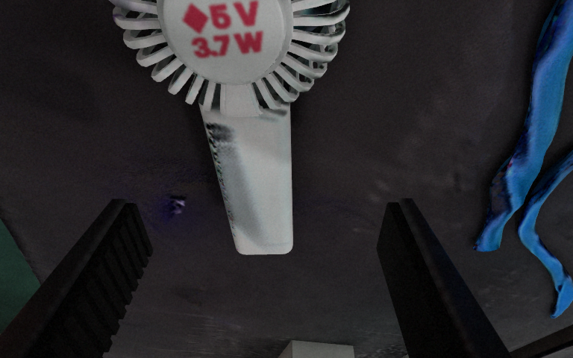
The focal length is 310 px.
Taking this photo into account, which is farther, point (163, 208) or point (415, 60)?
point (163, 208)

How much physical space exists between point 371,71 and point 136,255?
10.1 cm

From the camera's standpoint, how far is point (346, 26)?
4.20 inches

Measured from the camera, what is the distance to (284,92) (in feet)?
0.28

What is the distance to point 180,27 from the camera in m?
0.07

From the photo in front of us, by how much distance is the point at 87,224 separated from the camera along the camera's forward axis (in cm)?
18.3

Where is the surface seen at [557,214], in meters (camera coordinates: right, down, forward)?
(0.153, 0.020, 0.177)

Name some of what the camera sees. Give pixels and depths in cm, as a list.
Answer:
- blue strap [544, 121]: 12.7 cm
- white fan [257, 169]: 11.2 cm

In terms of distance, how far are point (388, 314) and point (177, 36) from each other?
27.5 cm

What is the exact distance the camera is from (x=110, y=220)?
0.272 feet

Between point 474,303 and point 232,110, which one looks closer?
point 474,303

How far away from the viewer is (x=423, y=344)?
2.62 inches

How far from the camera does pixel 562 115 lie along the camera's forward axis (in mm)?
131

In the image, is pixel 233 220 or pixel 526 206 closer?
pixel 233 220

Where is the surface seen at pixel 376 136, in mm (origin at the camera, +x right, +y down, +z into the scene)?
(40, -19, 139)

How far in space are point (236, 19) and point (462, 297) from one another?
76mm

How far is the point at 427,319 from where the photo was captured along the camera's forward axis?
65 millimetres

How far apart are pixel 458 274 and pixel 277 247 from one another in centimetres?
9.0
